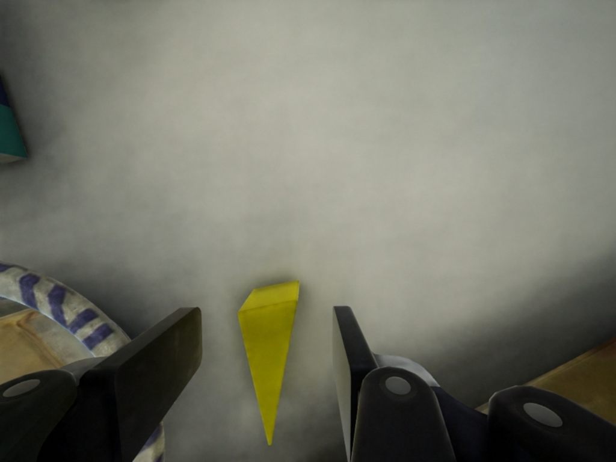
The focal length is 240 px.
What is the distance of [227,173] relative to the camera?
0.12 metres

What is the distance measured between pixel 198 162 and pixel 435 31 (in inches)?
5.30

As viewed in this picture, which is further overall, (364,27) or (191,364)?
(364,27)

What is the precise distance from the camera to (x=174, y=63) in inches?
4.62

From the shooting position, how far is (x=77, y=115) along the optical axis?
11.9 centimetres

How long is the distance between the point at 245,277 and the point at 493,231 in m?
0.13

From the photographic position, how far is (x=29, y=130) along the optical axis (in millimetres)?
119

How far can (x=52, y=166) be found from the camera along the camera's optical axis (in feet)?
0.40

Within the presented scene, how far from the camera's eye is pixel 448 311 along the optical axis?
126 millimetres

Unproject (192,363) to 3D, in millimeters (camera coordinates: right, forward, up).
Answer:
(-38, 78, -44)

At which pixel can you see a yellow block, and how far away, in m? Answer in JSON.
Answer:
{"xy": [264, 337], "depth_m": 0.096}

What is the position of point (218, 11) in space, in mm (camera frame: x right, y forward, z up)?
(-44, 116, 107)

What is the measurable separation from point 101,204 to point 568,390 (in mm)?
221

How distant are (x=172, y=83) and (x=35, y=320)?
12.6cm

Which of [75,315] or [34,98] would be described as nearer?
[75,315]

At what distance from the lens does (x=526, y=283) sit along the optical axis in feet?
0.41

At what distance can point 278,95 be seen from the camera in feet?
0.39
